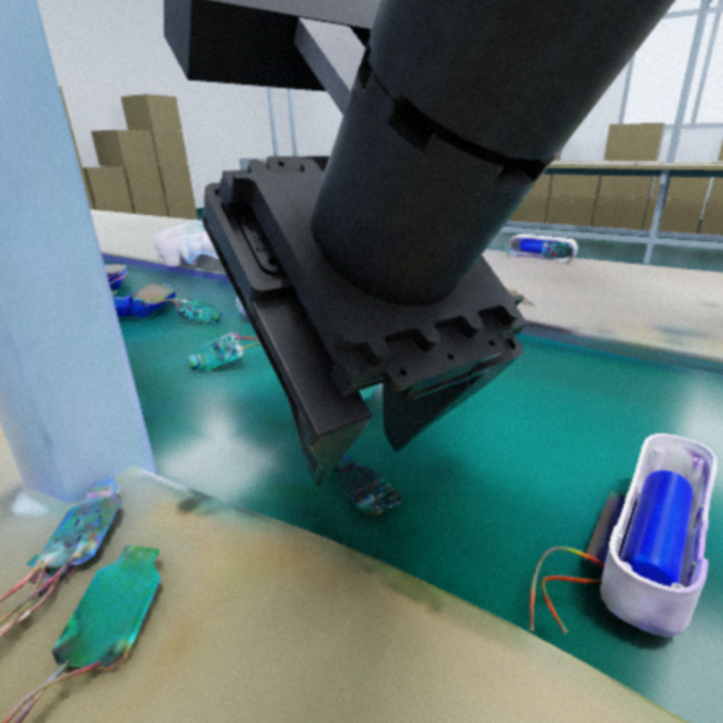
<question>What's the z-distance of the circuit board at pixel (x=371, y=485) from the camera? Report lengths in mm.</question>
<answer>225 mm</answer>
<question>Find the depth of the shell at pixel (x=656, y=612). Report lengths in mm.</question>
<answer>136 mm</answer>
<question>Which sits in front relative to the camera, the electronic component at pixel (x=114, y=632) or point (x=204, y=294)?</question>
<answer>The electronic component at pixel (x=114, y=632)</answer>
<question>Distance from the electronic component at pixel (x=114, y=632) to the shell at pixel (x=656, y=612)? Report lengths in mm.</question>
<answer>164 mm</answer>
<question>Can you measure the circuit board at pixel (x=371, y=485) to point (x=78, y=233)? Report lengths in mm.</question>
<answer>164 mm</answer>
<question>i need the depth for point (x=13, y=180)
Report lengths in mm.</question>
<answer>173 mm</answer>
